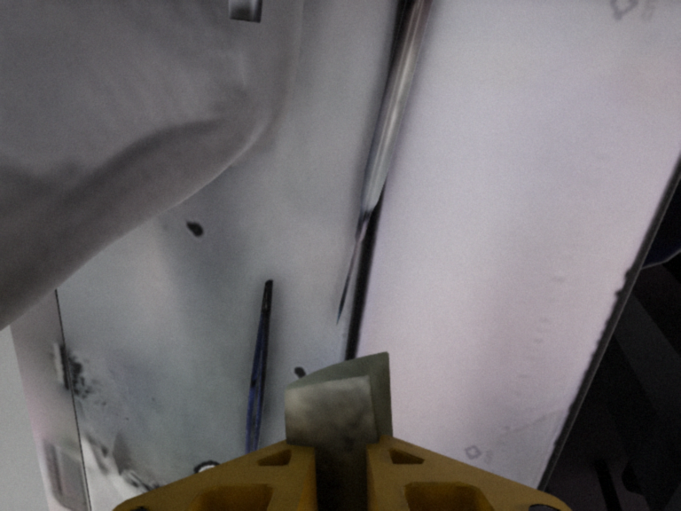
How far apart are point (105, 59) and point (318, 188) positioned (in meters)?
0.116

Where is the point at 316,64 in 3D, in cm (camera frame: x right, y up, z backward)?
(-1.0, 7.7, -18.4)

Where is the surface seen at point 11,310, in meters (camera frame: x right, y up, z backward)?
(-0.063, -0.011, -0.087)

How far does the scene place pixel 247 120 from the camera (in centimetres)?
15.2

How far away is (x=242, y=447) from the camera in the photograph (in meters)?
0.280

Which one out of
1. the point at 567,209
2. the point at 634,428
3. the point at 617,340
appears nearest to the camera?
the point at 567,209

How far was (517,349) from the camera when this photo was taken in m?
0.211

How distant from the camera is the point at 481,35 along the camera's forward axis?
167 mm

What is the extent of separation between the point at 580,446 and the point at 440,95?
1162mm

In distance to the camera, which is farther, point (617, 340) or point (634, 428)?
point (617, 340)

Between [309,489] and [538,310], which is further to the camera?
[538,310]

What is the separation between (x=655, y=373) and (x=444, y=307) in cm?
20.1

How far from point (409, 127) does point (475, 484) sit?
146 mm

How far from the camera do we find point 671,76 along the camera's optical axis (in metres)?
0.157

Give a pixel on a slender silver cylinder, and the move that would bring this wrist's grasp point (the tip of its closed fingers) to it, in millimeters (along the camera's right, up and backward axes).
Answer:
(387,124), offset (18, 91, -85)

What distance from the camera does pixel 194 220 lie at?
226mm

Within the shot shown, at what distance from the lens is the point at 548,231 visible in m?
0.187

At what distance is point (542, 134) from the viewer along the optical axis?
0.571ft
